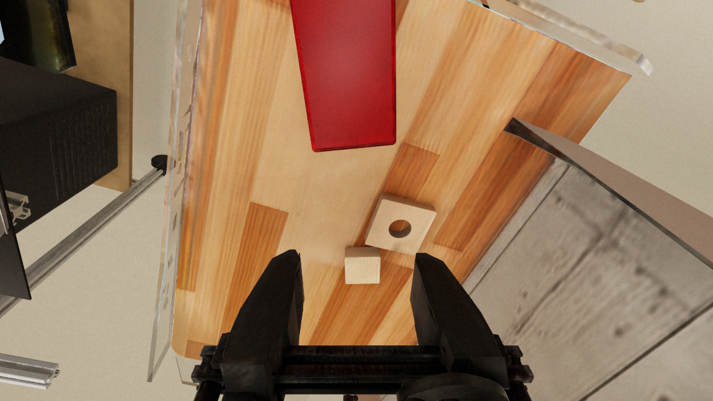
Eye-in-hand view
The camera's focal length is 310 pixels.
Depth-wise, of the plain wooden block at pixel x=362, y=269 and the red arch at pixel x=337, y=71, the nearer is the red arch.
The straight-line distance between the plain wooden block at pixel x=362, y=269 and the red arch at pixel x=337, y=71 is 188 mm.
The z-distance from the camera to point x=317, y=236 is 258 mm.
